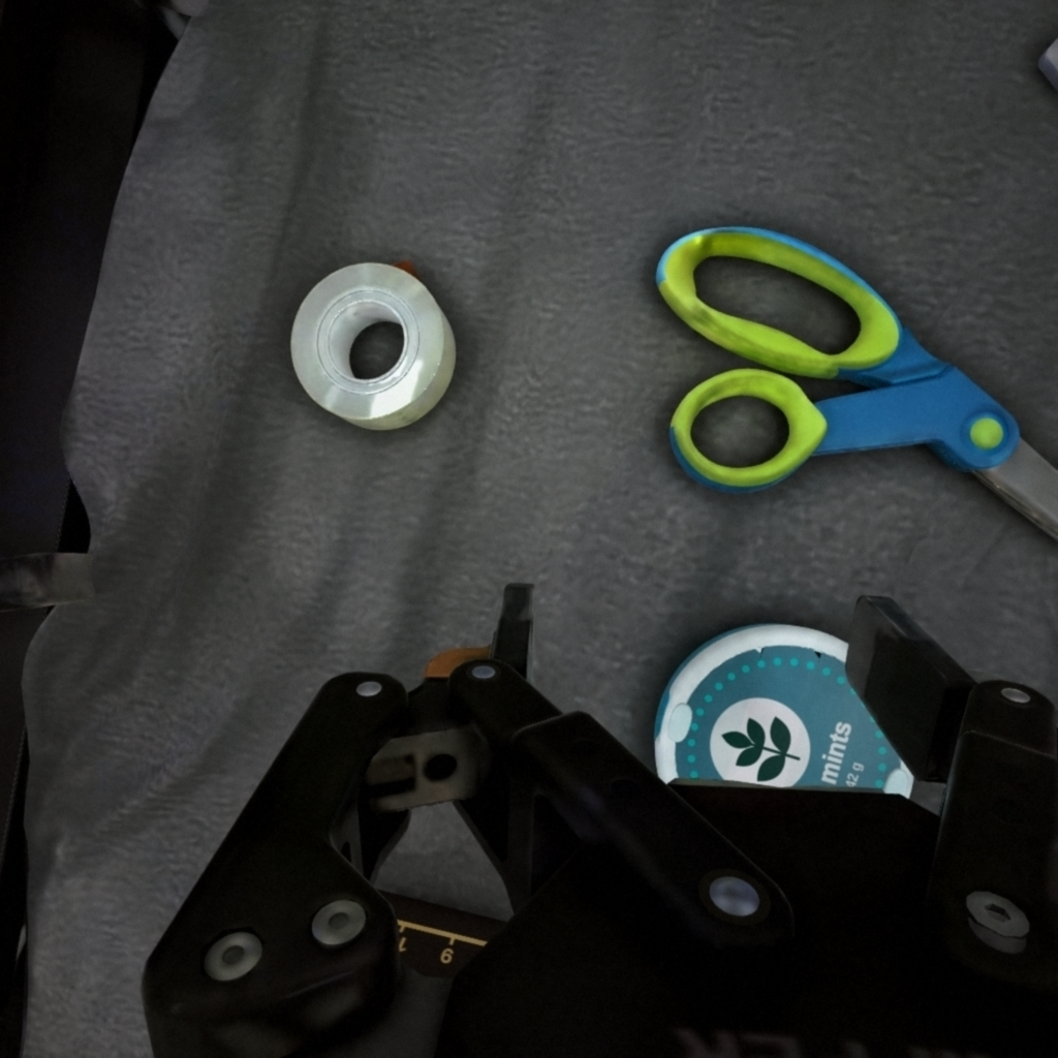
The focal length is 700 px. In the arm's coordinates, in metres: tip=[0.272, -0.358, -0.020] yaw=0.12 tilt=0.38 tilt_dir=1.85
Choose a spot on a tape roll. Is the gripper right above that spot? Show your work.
Tape roll: at (378, 397)
Going straight down, the gripper lands at: (662, 595)
Error right in the picture ~ -0.096 m
Error up in the picture ~ 0.063 m
Picture right, in the arm's axes = (cos(yaw), sin(yaw)) = (cos(0.12), sin(0.12)) = (0.993, 0.120)
Picture up, in the arm's axes = (-sin(yaw), cos(yaw)) = (-0.120, 0.993)
Move = error right * picture right + error up * picture up = -0.096 * (0.993, 0.120) + 0.063 * (-0.120, 0.993) = (-0.103, 0.051) m
Goal = tip + move = (0.272, -0.358) + (-0.103, 0.051) = (0.169, -0.307) m
Distance to move = sqrt((-0.103)**2 + 0.051**2) = 0.115 m
Lined up (within 0.02 m)? 0.115 >= 0.02, so no
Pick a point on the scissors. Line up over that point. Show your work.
Scissors: at (891, 361)
Going straight down, the gripper lands at: (662, 595)
Error right in the picture ~ 0.069 m
Error up in the picture ~ 0.078 m
Picture right, in the arm's axes = (cos(yaw), sin(yaw)) = (cos(0.12), sin(0.12)) = (0.993, 0.120)
Picture up, in the arm's axes = (-sin(yaw), cos(yaw)) = (-0.120, 0.993)
Move = error right * picture right + error up * picture up = 0.069 * (0.993, 0.120) + 0.078 * (-0.120, 0.993) = (0.059, 0.086) m
Goal = tip + move = (0.272, -0.358) + (0.059, 0.086) = (0.331, -0.272) m
Distance to move = sqrt(0.059**2 + 0.086**2) = 0.104 m
Lined up before the move (within 0.02 m)? 0.104 >= 0.02, so no
